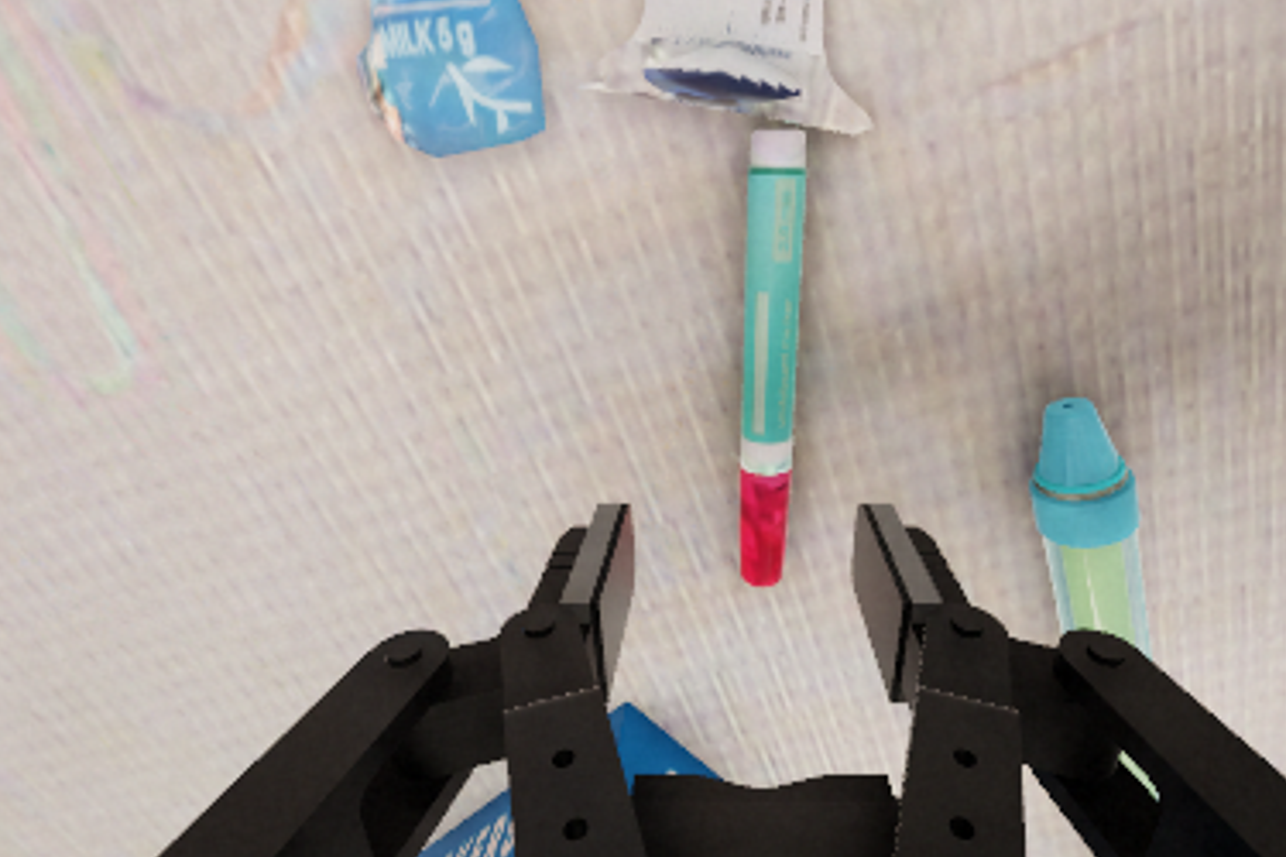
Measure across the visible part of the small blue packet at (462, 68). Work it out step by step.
Physical size ≈ 5.0 cm
Endpoints: (360, 81), (538, 59)
Size in pixels = √((538 - 360)² + (81 - 59)²) = 179 px
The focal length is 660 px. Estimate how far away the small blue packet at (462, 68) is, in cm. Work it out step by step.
Depth = focal length · physical size / size in pixels = 660 · 5.0 / 179 = 18.4 cm
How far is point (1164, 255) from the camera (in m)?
0.207
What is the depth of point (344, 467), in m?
0.234
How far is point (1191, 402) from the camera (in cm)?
22.6
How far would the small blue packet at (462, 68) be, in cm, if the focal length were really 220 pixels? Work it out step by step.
Depth = focal length · physical size / size in pixels = 220 · 5.0 / 179 = 6.1 cm
